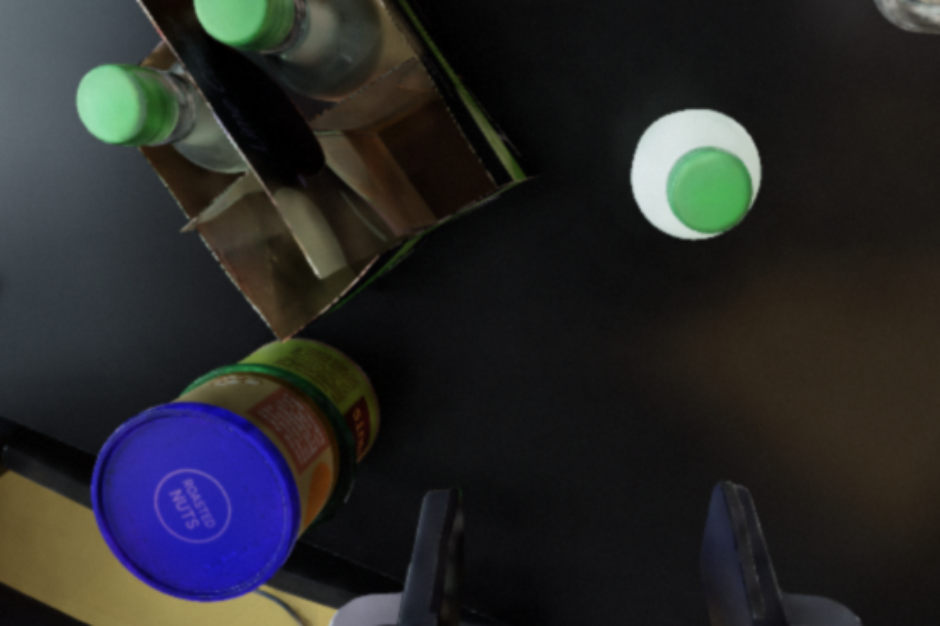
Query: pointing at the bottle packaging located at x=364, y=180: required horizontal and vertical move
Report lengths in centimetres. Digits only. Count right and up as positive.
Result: (-8.3, 0.8)
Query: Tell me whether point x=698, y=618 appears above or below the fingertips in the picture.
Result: below
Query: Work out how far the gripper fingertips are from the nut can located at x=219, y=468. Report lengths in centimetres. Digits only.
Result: 22.2
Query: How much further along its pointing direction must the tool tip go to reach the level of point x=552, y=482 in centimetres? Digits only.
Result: 24.1
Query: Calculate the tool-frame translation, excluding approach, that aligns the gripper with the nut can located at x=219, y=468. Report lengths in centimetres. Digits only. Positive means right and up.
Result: (-14.0, -9.4)
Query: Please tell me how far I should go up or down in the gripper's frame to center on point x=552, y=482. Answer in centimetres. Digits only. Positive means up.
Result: -17.3
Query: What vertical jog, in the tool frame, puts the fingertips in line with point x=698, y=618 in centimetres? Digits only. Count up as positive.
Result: -25.0
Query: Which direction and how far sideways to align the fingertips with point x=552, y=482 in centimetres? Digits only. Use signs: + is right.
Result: -0.1
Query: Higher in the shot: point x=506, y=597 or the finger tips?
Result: the finger tips
